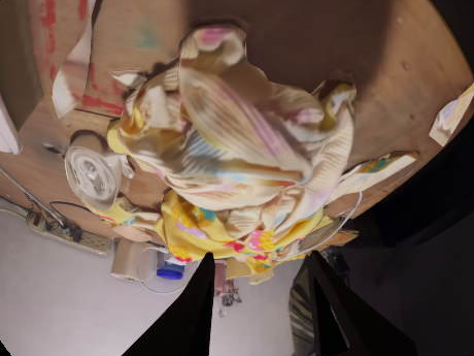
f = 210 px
**Question:** The surface at (x=223, y=37): nearer than 0.094 meters to the end effector's fingertips?
**Answer:** no

**Question:** The white elastic roll within 0.5 meters of the fingers' ends?
**Answer:** yes

**Question:** What's the lateral misalignment of the pinkish-white strip at (x=70, y=93) relative to the jaws?
**Answer:** Best guess: 0.151 meters to the left.

**Question:** How far should the end effector advance along its axis to be level with the surface at (x=237, y=176)?
**Answer:** 0.040 meters or so.

